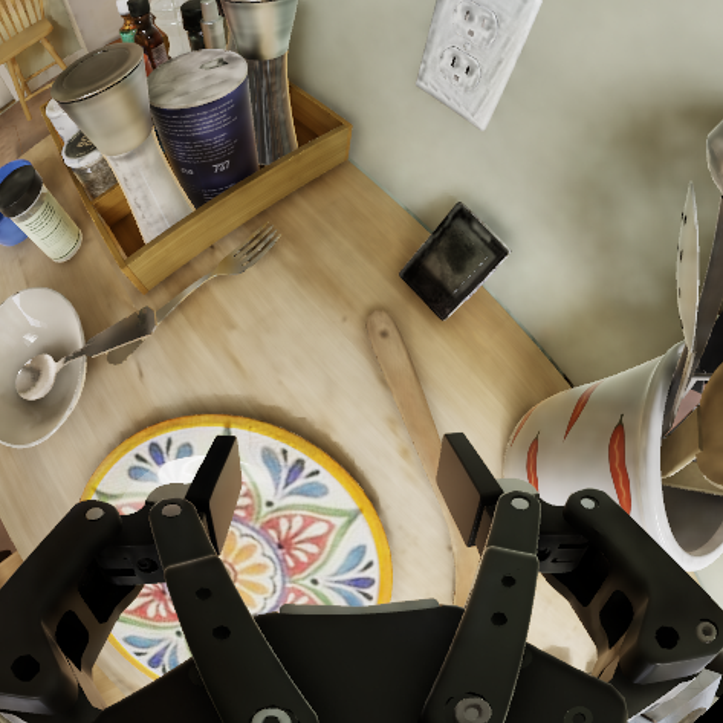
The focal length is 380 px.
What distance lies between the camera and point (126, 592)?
7.1 cm

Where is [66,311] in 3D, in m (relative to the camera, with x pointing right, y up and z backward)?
(-0.252, 0.037, -0.253)

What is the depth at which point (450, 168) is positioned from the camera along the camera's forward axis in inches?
11.46

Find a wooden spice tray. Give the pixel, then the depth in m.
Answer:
(196, 234), 0.300 m

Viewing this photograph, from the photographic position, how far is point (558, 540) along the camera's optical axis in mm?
80

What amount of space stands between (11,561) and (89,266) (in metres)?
0.37

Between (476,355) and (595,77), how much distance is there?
0.25 meters

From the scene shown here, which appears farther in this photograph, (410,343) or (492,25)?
(410,343)

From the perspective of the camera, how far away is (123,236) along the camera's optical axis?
0.31 metres

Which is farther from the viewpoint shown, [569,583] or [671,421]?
[671,421]

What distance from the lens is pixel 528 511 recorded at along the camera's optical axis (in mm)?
82

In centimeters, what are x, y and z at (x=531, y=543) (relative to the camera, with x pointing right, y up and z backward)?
(3.8, -4.0, -7.1)

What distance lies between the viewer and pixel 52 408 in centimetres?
26.2

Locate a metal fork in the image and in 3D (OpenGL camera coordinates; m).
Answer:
(226,268), at (-0.123, 0.084, -0.324)

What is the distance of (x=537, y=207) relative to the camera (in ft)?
0.82

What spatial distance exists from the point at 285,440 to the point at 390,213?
9.69 inches

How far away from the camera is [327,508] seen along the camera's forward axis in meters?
0.28

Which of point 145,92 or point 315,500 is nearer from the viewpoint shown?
point 145,92

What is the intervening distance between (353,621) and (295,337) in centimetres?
27.9

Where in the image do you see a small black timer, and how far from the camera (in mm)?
(439, 286), 320 mm
